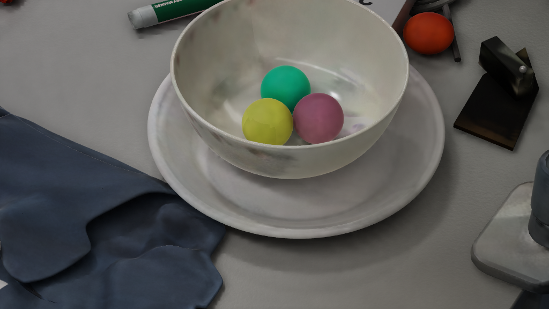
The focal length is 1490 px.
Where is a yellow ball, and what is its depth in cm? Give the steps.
Position in the image: (274, 127)
Opposite edges: (242, 117), (293, 124)
Size in pixels = sqrt((293 - 242)^2 + (124 - 117)^2) = 51 px
Real size: about 3.9 cm
Distance = focal length * real size / size in pixels = 1490 * 3.9 / 51 = 113.9 cm
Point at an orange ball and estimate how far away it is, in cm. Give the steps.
Position in the image: (418, 29)
Opposite edges: (403, 33), (454, 33)
Size in pixels = 454 - 403 = 51 px
Real size: about 4.2 cm
Distance = focal length * real size / size in pixels = 1490 * 4.2 / 51 = 122.7 cm
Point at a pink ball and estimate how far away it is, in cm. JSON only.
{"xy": [315, 114], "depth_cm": 111.6}
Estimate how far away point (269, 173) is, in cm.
108.4
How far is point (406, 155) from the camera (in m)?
1.141
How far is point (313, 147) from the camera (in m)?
1.048
